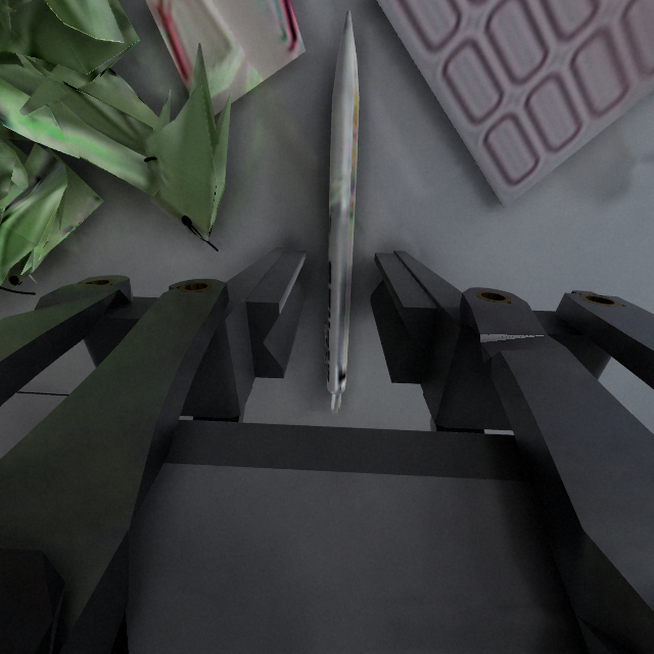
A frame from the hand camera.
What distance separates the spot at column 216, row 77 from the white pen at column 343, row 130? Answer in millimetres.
About 44 mm.

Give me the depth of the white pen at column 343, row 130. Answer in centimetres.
About 8.7 cm.

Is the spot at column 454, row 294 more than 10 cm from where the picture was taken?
No.

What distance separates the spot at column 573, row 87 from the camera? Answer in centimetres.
8.6 cm from the camera.

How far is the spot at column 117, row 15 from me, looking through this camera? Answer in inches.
It's about 2.9 in away.

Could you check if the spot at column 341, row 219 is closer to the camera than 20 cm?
Yes.

